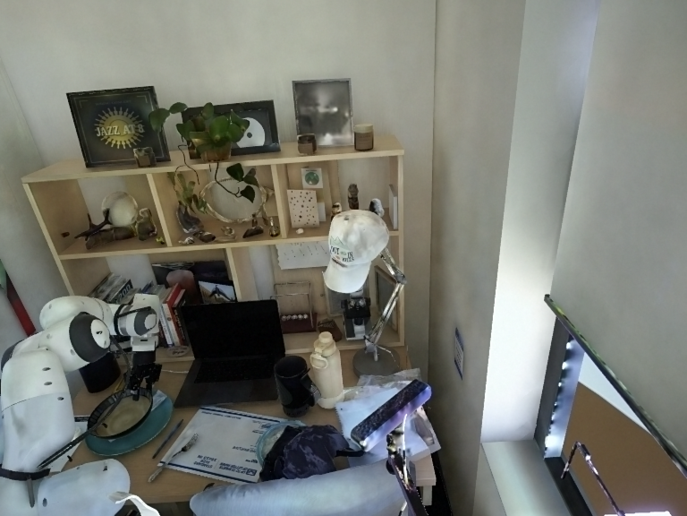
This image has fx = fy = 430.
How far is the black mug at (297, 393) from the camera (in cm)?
138.2
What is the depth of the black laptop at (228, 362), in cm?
150.1
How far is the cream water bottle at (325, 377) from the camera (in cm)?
135.1
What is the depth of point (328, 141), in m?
1.414
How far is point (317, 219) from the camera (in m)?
1.503
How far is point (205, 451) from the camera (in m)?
1.284
